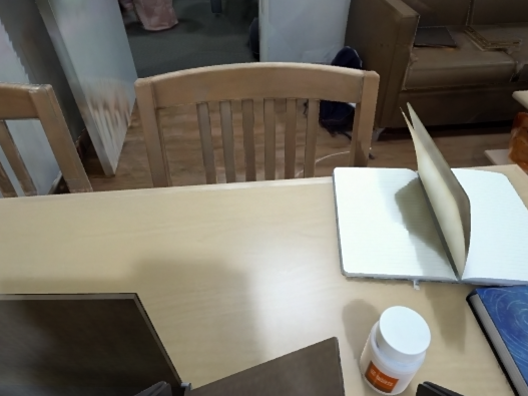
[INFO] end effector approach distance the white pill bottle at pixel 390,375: 16.6 cm
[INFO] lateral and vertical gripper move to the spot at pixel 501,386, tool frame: 23.2 cm to the right and 25.4 cm down
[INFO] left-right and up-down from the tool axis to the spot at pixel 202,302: 8.6 cm to the left and 22.7 cm down
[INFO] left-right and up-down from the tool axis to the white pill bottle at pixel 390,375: 10.6 cm to the right and 21.0 cm down
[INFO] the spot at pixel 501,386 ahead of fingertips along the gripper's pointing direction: 18.8 cm
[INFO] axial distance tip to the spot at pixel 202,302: 27.8 cm
